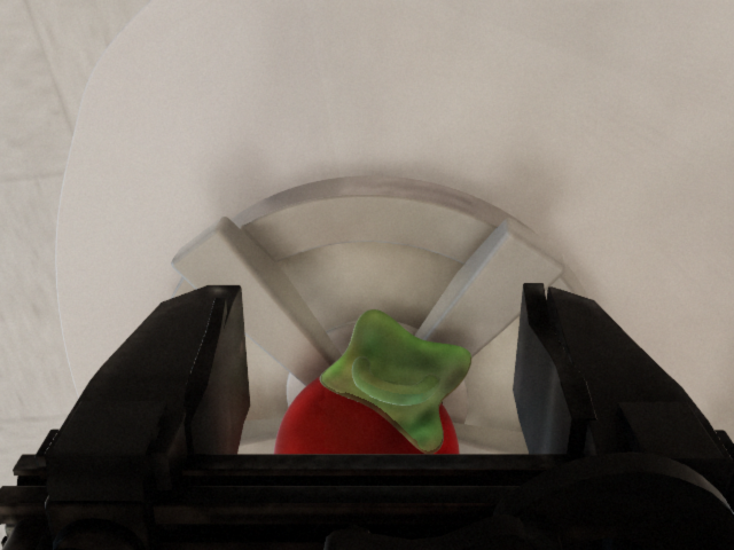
Would the point at [364, 266] be more than 40 cm from the camera in this shot? Write 1 for yes and 0 for no.
0
Can you estimate how far the point at [251, 303] is from the point at [533, 415]? Reply in plain English.
Taking depth into account, the point at [533, 415] and the point at [251, 303] are 8.6 cm apart.
Please determine how far apart the point at [283, 337] and the point at [604, 450] are. Reply in plain English.
As the crow flies, the point at [283, 337] to the point at [604, 450] is 11.1 cm.
When you look at this picture and think about how far things are from the camera, which would you say is nearer, the point at [304, 418] or the point at [668, 419]? Reply in plain English.
The point at [304, 418] and the point at [668, 419] differ in depth, and the closer of them is the point at [668, 419].
Guess how far the point at [251, 303] is from the lens. Reply in plain English.
Measured from the camera, the point at [251, 303] is 19.3 cm away.
How far is the point at [533, 415] from me, looking through this camera? Reply in plain English.
From the lens, the point at [533, 415] is about 13.1 cm away.
Say which is more distant from the camera: the point at [283, 337] or the point at [604, 450]. Reply in plain English.
As for the point at [283, 337] and the point at [604, 450], the farther away is the point at [283, 337].
